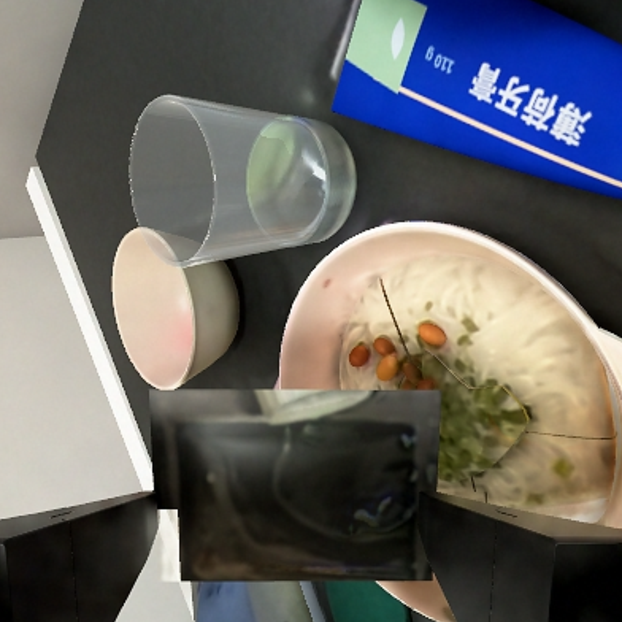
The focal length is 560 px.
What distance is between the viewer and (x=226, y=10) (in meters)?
0.343

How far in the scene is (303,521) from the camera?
15.8 cm

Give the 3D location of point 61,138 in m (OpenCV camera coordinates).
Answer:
(-0.245, -0.168, 0.550)

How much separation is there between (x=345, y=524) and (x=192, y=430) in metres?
0.051

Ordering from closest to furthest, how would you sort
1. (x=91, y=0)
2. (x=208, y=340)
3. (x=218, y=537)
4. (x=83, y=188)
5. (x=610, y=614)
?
(x=610, y=614) < (x=218, y=537) < (x=208, y=340) < (x=91, y=0) < (x=83, y=188)

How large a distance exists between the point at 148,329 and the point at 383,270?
0.223 metres

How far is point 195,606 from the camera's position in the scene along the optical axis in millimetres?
371

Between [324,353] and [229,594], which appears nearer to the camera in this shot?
[324,353]

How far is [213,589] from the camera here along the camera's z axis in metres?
0.361

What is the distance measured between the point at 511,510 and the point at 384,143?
7.68 inches

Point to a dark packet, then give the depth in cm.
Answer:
[251,500], 15.7 cm

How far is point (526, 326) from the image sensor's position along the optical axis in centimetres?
20.2

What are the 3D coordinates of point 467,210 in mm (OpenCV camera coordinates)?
(68, -44, 248)

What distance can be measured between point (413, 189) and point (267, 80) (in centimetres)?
12.1

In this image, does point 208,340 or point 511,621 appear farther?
point 208,340

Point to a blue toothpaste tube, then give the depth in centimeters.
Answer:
[505, 65], 20.4 centimeters

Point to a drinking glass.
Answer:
(199, 151)

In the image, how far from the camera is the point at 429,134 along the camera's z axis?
0.241 m

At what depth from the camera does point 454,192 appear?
252mm

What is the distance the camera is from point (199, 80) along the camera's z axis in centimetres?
37.3
